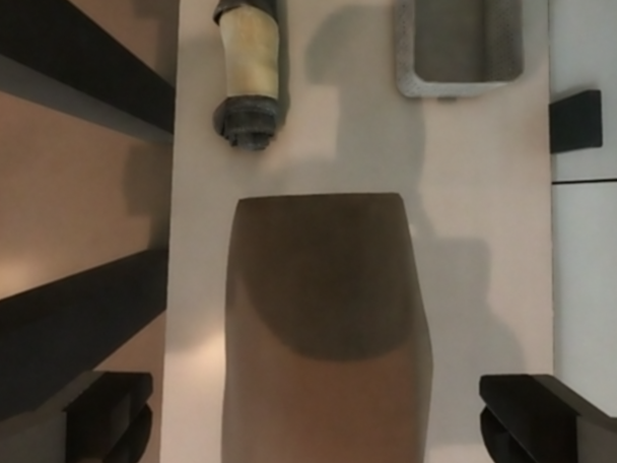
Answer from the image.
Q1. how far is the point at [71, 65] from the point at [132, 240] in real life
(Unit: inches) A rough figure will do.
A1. 28 inches.

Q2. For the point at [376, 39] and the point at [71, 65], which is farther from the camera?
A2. The point at [71, 65].

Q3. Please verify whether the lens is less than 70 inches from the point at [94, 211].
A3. Yes.

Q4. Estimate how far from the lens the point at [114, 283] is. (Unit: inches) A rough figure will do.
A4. 27 inches.

